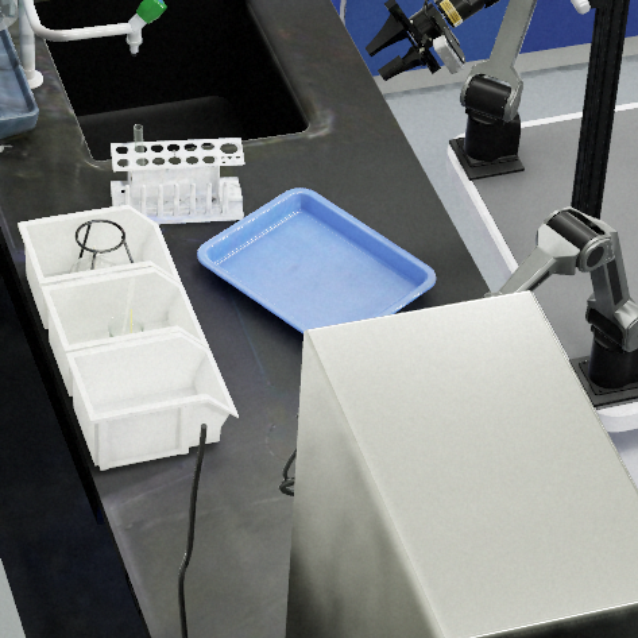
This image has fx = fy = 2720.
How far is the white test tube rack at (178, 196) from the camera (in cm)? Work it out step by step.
True size ≈ 22.5 cm
Edges: (110, 184), (238, 179)
Size in the image = √((238 - 110)² + (184 - 179)²) = 128 px
Depth = focal length · true size / size in the image = 2720 · 22.5 / 128 = 478.1 cm
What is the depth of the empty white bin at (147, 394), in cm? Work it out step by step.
True size ≈ 24.1 cm
Edges: (75, 413), (225, 383)
Size in the image = √((225 - 75)² + (413 - 383)²) = 153 px
Depth = focal length · true size / size in the image = 2720 · 24.1 / 153 = 428.4 cm
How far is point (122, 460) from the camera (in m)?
4.28
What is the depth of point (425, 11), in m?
4.50
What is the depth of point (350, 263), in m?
4.67
